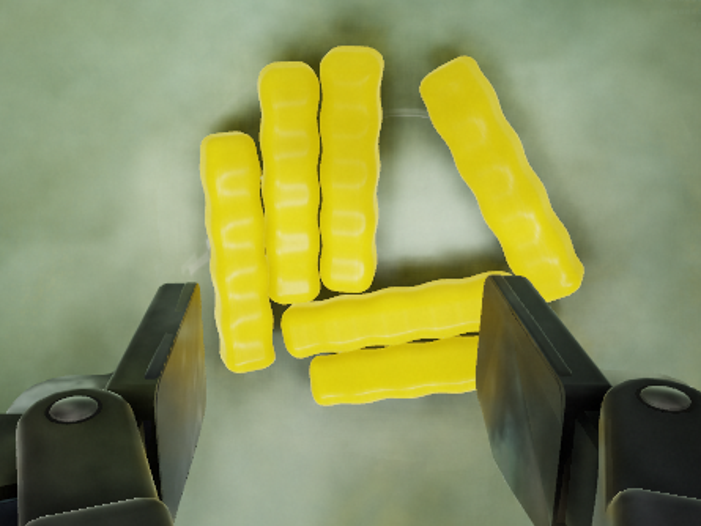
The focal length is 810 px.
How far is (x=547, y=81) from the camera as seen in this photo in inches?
6.36

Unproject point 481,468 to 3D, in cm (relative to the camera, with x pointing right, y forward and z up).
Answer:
(2.9, 18.2, -4.5)

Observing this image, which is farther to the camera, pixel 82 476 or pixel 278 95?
pixel 278 95

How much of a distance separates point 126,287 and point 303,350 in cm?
4.1

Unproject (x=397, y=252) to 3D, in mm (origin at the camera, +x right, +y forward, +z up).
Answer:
(11, 186, 2)

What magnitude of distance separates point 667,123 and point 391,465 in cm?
9.4

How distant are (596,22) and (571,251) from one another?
0.151 ft

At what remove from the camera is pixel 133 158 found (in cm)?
16.7

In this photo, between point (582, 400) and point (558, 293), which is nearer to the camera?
point (582, 400)

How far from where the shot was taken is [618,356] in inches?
6.75

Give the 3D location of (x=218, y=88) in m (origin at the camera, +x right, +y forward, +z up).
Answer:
(-0.028, 0.168, 0.036)

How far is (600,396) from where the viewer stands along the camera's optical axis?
95mm

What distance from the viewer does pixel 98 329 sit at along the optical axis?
0.170m

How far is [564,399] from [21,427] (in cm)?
6.0

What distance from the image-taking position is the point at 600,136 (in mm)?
162

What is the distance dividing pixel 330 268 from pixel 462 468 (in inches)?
2.12

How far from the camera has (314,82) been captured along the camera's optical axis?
0.160 meters

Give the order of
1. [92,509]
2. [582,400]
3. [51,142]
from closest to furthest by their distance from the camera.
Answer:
[92,509] → [582,400] → [51,142]

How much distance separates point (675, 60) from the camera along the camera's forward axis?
0.458ft

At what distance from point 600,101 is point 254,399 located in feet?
0.325

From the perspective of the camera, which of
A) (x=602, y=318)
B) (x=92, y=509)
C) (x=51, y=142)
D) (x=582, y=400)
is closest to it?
(x=92, y=509)

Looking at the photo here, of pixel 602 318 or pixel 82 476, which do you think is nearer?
pixel 82 476

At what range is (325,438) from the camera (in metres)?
0.190
